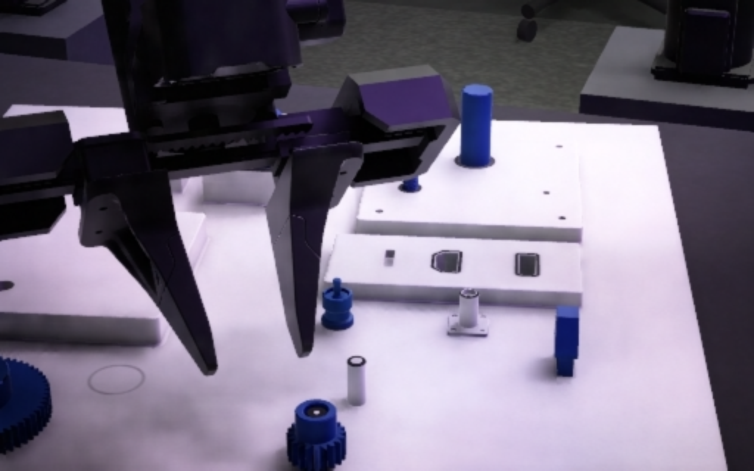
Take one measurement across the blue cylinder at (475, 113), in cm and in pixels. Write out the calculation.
Real size ~ 4.4 cm
Endpoints: (474, 167), (477, 83)
Apparent size = sqrt((477 - 474)**2 + (167 - 83)**2) = 84 px
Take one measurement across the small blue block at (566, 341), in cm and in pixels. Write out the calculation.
Real size ~ 2.9 cm
Endpoints: (566, 306), (566, 376)
Apparent size = 376 - 306 = 70 px
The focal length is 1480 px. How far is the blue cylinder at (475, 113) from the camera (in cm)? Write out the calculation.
Depth = focal length * real size / apparent size = 1480 * 4.4 / 84 = 77.5 cm
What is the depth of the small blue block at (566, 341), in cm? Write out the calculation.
Depth = focal length * real size / apparent size = 1480 * 2.9 / 70 = 61.3 cm
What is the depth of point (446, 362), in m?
0.62
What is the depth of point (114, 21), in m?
0.57
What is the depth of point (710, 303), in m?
0.68
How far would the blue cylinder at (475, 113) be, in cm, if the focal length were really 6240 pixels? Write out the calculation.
Depth = focal length * real size / apparent size = 6240 * 4.4 / 84 = 326.9 cm
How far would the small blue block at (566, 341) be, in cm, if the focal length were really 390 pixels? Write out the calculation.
Depth = focal length * real size / apparent size = 390 * 2.9 / 70 = 16.2 cm
